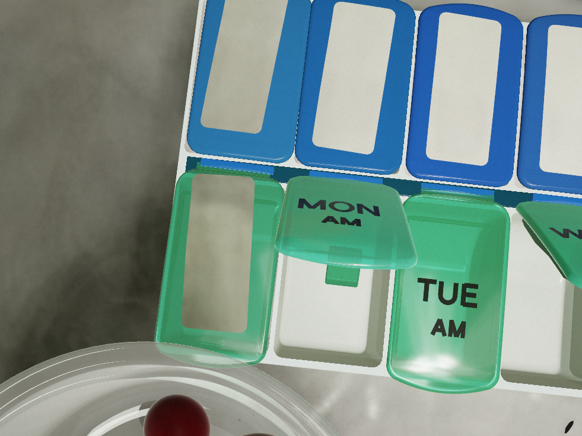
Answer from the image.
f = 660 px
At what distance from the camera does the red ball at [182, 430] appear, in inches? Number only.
6.1
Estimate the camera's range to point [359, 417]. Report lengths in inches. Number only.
7.0
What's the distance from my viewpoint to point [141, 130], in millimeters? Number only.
185
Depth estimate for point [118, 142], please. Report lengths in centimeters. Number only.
18.4
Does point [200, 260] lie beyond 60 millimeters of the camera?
Yes
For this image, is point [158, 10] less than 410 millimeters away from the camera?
Yes
